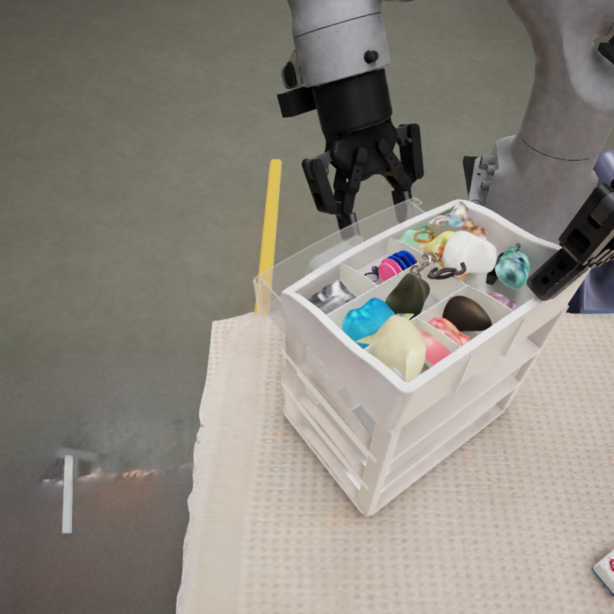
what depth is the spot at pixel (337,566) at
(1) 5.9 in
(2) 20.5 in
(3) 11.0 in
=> 2
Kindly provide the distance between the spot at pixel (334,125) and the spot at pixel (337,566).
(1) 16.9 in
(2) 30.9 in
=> 1
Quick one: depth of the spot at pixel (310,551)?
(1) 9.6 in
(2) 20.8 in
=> 2
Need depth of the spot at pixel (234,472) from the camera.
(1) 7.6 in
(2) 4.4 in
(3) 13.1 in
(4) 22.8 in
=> 4
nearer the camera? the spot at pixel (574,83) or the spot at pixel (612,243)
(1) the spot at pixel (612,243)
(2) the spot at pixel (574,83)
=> 1
